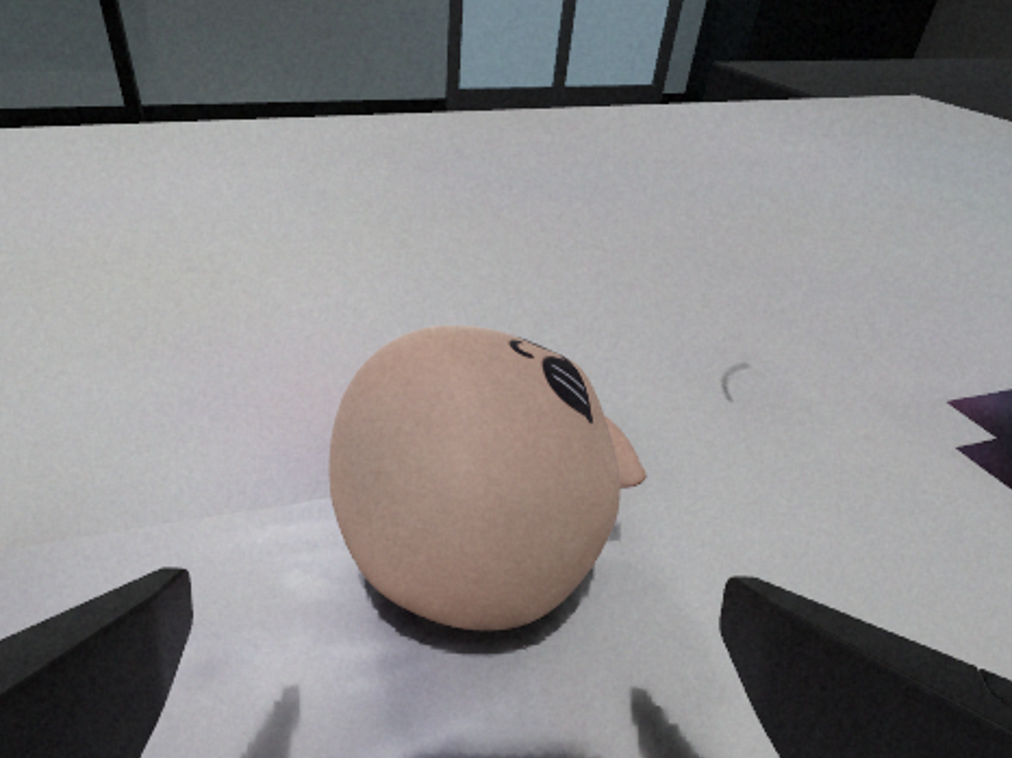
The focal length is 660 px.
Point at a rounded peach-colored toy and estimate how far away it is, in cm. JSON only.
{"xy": [446, 504], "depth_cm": 14.9}
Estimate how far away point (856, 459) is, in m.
0.261
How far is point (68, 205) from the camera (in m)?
0.457
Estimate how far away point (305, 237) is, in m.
0.422
